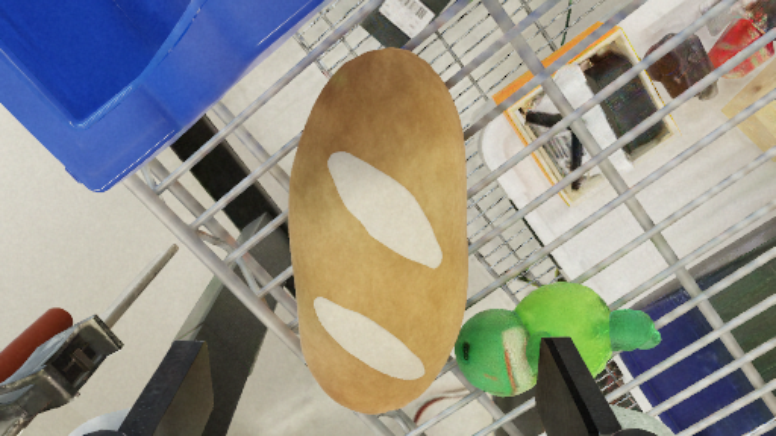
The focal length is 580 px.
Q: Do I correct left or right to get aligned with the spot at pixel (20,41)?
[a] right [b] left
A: b
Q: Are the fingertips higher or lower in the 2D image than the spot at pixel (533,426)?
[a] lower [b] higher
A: b
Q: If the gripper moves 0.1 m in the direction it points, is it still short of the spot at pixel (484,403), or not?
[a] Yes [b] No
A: b
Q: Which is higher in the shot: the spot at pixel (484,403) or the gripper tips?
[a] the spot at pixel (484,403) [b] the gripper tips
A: b
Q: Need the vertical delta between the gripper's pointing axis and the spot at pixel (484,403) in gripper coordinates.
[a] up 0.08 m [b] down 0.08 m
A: b
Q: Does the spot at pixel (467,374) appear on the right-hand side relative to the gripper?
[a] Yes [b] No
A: a
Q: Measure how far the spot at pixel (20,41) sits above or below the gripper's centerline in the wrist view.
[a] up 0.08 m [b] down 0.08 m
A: a
